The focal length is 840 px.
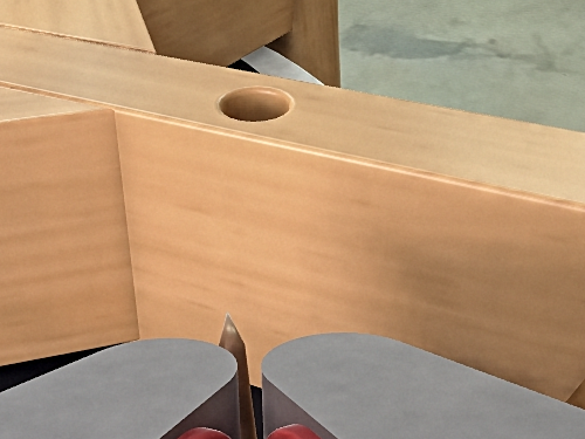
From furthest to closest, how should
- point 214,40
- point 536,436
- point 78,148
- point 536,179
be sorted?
point 214,40 → point 78,148 → point 536,179 → point 536,436

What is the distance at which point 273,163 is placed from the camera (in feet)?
0.476

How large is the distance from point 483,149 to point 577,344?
36 millimetres

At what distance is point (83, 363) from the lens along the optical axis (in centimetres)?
9.9

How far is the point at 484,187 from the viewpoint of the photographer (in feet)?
0.432

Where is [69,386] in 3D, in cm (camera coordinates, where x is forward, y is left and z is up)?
(9.3, 2.5, -1.9)

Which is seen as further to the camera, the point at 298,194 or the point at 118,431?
the point at 298,194

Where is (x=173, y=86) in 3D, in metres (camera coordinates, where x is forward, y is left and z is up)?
(0.160, 0.023, 0.026)

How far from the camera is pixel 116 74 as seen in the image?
16.5cm

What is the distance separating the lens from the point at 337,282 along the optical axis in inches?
6.05

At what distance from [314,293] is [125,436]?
7.9cm

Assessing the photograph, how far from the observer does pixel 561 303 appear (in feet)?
0.450

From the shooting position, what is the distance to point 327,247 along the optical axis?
0.150 meters

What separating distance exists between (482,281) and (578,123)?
1905 millimetres

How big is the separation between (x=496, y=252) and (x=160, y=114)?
0.208 feet

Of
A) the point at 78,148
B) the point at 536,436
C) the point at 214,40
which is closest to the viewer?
the point at 536,436

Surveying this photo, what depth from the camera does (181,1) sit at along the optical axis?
276 millimetres

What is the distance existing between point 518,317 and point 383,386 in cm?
5.8

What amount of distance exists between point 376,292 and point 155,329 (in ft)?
0.182

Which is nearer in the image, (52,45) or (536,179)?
(536,179)

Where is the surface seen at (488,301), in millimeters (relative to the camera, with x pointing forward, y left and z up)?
(143, -33, -14)

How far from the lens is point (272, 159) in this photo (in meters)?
0.145

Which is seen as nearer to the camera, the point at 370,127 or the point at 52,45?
the point at 370,127
